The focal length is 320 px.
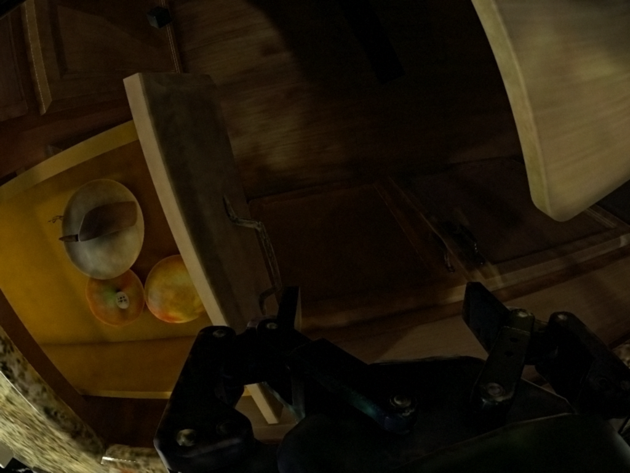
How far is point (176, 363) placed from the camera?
0.315 metres

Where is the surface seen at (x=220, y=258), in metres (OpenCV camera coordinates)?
(-0.062, 0.014, 0.203)

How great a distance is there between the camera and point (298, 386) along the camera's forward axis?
3.59 inches

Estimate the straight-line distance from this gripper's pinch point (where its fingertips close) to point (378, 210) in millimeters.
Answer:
569

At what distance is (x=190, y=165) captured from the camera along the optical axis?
175 millimetres

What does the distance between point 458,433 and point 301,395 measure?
49 millimetres

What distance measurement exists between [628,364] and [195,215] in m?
0.440

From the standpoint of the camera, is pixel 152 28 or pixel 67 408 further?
pixel 152 28

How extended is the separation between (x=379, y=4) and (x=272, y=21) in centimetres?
33.5

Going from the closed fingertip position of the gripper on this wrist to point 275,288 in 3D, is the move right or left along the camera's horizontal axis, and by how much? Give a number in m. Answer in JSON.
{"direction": "left", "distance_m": 0.070}

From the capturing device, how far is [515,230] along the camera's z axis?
1.751ft

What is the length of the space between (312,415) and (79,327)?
440 mm

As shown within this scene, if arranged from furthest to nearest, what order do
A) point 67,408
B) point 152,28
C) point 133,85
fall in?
point 152,28 > point 67,408 > point 133,85

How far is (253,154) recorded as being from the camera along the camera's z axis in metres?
0.994

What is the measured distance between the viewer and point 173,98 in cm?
15.9

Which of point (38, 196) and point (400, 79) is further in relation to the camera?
point (400, 79)

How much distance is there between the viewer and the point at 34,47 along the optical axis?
236 mm

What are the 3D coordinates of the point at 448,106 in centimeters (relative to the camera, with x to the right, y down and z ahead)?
(44.8, -43.5, 94.0)

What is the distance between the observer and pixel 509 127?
972mm

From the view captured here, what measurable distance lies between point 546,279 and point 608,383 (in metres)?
0.446

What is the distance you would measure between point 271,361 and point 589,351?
0.116m

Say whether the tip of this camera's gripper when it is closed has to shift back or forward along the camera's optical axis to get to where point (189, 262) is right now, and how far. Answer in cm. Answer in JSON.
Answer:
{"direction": "forward", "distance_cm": 2.0}

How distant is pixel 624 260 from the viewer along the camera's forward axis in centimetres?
35.6

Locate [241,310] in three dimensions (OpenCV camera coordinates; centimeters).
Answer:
(-5.4, 5.4, 22.4)

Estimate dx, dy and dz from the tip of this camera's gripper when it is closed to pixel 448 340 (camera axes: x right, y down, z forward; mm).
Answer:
(125, 95, 179)

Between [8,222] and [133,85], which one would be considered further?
[8,222]

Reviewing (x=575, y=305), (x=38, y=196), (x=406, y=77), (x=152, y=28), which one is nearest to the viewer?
(x=38, y=196)
